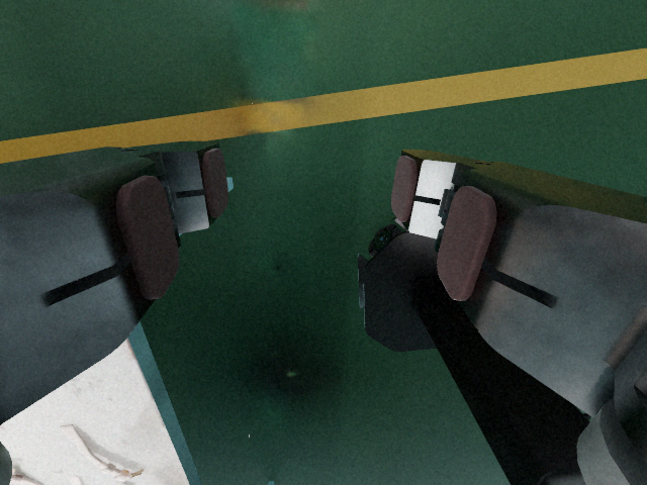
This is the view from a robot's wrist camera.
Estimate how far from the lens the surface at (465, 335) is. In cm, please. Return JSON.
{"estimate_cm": 65.1}
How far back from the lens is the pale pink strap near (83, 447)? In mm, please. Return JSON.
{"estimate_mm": 388}
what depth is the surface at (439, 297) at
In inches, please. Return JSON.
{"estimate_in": 31.1}
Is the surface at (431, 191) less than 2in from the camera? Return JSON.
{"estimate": false}
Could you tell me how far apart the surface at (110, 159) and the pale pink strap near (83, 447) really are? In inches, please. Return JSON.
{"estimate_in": 21.8}
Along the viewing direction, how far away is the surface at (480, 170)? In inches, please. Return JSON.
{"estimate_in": 3.1}
